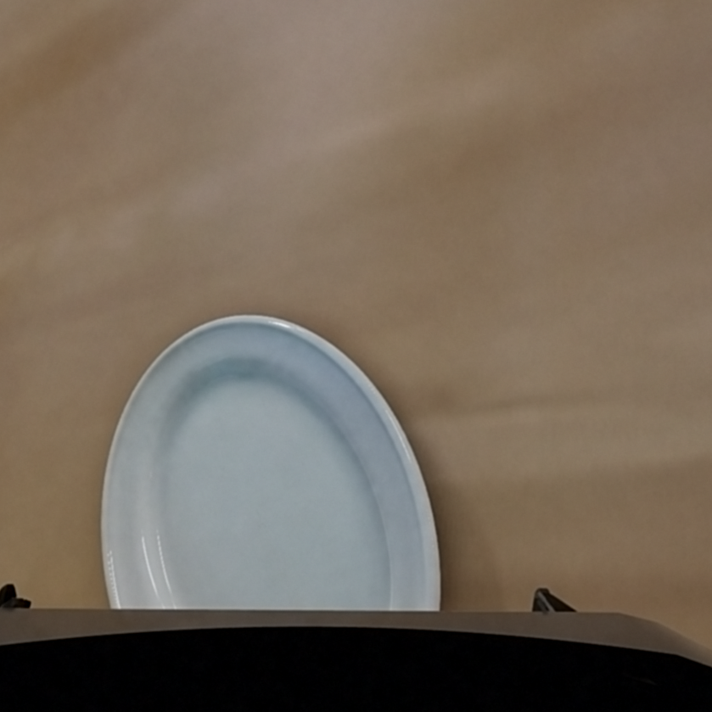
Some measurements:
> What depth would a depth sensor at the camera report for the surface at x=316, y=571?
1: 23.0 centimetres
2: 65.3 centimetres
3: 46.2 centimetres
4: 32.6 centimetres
1
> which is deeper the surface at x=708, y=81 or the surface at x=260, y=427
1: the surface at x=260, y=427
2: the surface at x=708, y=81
1
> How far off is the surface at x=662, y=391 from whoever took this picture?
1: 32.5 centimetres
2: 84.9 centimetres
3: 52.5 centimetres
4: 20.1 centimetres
4
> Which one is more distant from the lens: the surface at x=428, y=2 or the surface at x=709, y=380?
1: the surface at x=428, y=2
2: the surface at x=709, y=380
1
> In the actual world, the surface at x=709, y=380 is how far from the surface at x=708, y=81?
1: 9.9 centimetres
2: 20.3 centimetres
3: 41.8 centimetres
1
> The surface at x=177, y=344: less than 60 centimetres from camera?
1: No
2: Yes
2
